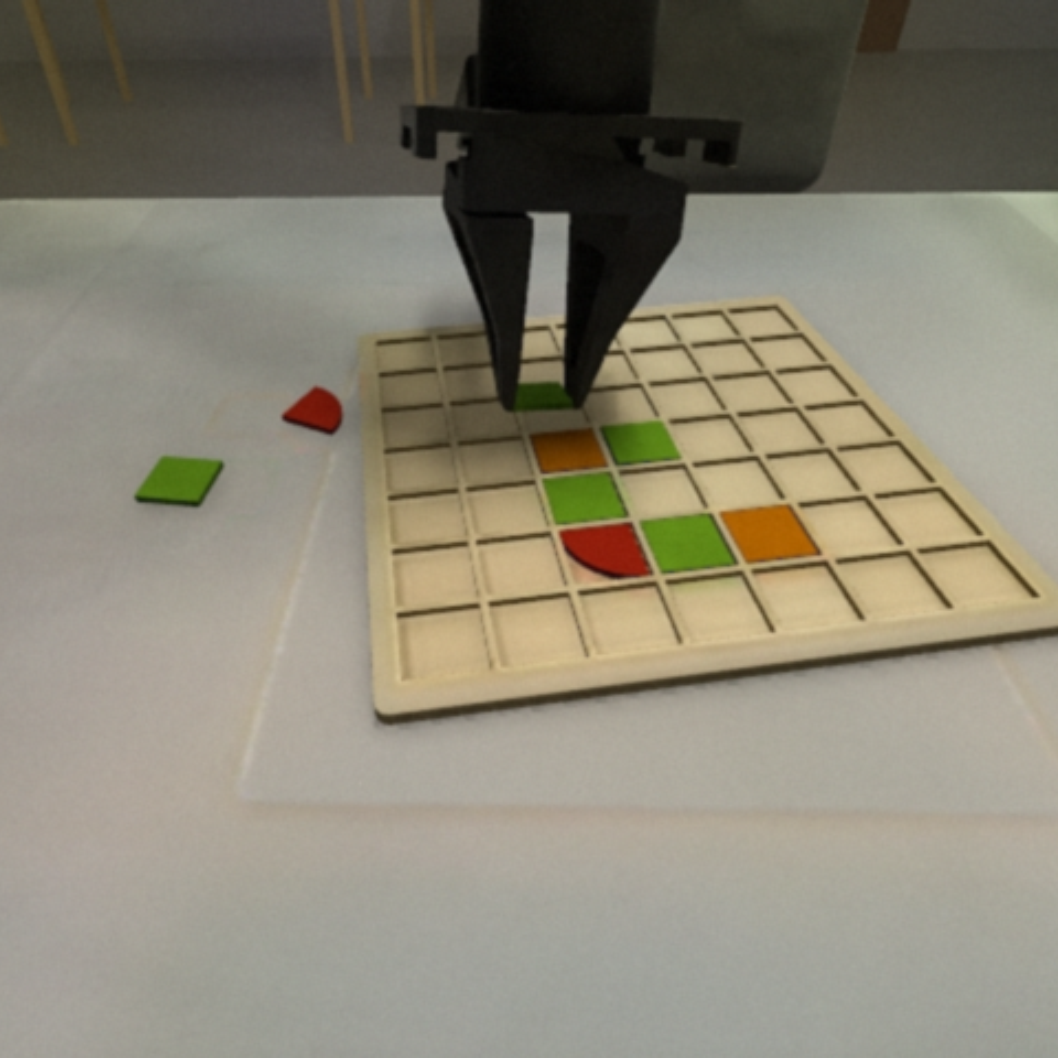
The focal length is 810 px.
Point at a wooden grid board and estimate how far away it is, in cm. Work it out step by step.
Position in the image: (867, 501)
Edge pixels: (366, 530), (934, 455)
Apparent span = sqrt((934 - 366)^2 + (530 - 455)^2) = 573 px
True span: about 21.9 cm
Depth = focal length * true span / apparent span = 810 * 21.9 / 573 = 31.0 cm
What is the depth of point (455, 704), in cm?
23.3
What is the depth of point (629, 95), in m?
0.247
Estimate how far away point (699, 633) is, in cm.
25.4
